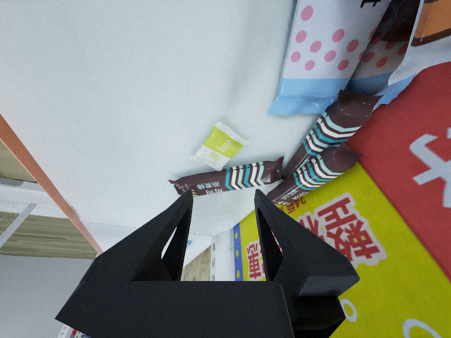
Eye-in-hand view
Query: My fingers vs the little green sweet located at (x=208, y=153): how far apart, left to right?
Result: Left: 1.6 cm.
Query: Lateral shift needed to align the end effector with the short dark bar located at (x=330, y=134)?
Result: Right: 8.9 cm.
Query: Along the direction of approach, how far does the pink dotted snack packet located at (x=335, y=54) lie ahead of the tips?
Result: 2.3 cm.
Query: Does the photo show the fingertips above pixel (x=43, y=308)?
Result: Yes.
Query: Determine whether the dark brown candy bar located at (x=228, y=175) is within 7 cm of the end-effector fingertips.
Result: Yes.
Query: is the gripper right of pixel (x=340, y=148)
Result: No.
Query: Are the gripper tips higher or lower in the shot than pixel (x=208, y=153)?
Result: Lower.
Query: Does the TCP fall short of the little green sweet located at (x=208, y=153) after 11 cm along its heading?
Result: No.
